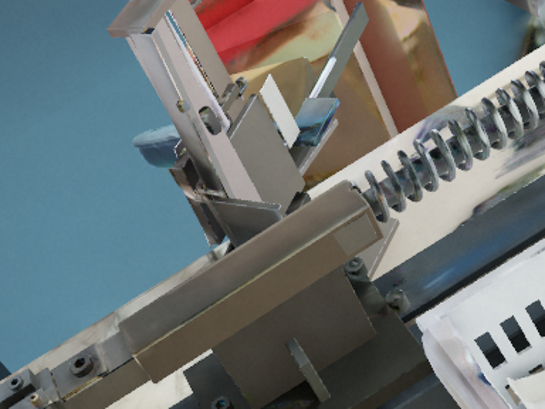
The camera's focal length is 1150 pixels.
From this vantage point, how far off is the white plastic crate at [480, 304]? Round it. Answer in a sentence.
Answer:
The depth of the white plastic crate at [480, 304] is 26 inches.
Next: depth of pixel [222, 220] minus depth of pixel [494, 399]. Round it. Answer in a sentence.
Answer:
In this image, pixel [222, 220] is behind pixel [494, 399] by roughly 7 inches.
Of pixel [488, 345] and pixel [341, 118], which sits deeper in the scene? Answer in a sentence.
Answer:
Of pixel [488, 345] and pixel [341, 118], the one with the larger depth is pixel [341, 118].
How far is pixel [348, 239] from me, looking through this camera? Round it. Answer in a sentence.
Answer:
Relative to the camera, pixel [348, 239] sits at a depth of 26 inches.
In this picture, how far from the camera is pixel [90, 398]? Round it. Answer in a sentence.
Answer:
The depth of pixel [90, 398] is 26 inches.
